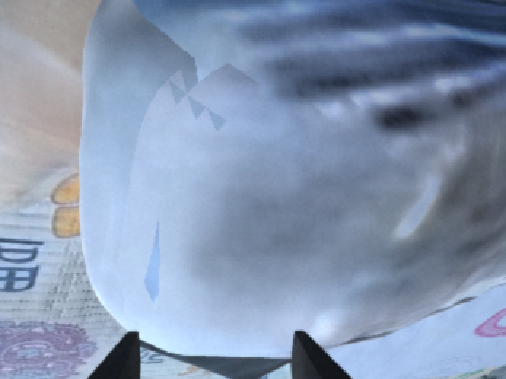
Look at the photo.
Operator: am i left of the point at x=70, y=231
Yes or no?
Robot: no
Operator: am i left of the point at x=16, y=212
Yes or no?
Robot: no
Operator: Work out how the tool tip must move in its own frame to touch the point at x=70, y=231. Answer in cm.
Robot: left by 9.5 centimeters; down by 6.6 centimeters; forward by 17.9 centimeters
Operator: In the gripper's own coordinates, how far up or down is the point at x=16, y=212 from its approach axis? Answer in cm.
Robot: down by 4.3 centimeters
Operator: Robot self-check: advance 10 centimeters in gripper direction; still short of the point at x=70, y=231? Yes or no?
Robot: yes
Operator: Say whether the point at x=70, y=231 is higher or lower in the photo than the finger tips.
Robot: higher
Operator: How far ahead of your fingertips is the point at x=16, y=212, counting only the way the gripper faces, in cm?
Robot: around 16.3 centimeters
